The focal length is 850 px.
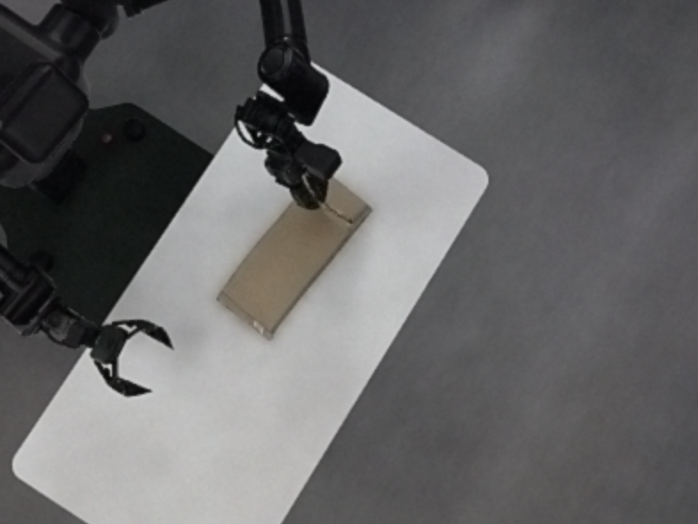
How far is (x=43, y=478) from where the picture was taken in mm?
1888

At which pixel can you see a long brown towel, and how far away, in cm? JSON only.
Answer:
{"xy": [317, 231], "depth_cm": 201.8}

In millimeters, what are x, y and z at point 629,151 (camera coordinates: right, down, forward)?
(967, -380, 2988)

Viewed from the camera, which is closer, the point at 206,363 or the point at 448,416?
the point at 206,363

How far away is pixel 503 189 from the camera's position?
2921mm

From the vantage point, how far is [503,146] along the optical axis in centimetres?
294.2

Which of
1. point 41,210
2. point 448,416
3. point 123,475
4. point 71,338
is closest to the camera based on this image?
point 71,338

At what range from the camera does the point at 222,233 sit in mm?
2005

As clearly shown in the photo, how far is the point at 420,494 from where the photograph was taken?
9.013 ft

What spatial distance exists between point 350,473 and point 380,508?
0.483ft

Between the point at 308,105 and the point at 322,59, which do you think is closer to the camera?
the point at 308,105

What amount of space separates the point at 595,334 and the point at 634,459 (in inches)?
16.58

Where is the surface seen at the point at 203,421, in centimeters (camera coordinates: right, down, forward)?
(-33.5, 36.8, 193.9)

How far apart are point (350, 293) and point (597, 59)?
1.54 metres

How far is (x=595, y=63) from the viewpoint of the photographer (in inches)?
118.94

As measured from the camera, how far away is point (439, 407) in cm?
279.3

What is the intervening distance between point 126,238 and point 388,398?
0.99 meters

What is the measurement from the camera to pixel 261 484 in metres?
1.93
